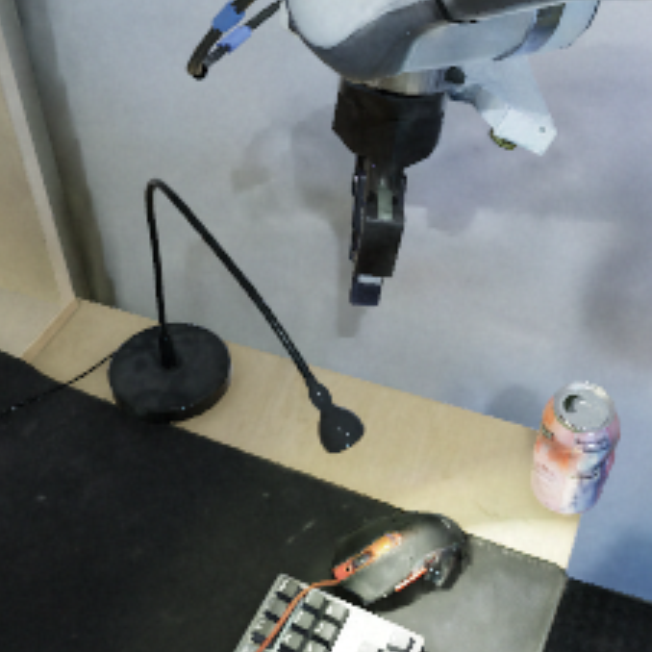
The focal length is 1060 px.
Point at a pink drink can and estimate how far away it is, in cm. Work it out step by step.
Position in the image: (558, 463)
Opposite edges: (559, 513), (591, 384)
Size in pixels = √((591 − 559)² + (513 − 384)²) = 133 px
True size ≈ 12.4 cm
Distance = focal length × true size ÷ size in pixels = 1060 × 12.4 ÷ 133 = 98.8 cm
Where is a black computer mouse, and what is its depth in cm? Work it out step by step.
Position in the image: (439, 549)
Opposite edges: (332, 571), (463, 535)
Size in pixels = √((463 − 332)² + (571 − 535)²) = 136 px
True size ≈ 11.6 cm
Distance = focal length × true size ÷ size in pixels = 1060 × 11.6 ÷ 136 = 90.4 cm
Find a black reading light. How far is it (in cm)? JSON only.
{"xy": [194, 376], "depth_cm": 105.3}
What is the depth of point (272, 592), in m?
0.87
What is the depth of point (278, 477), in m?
0.99
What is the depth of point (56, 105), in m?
1.46
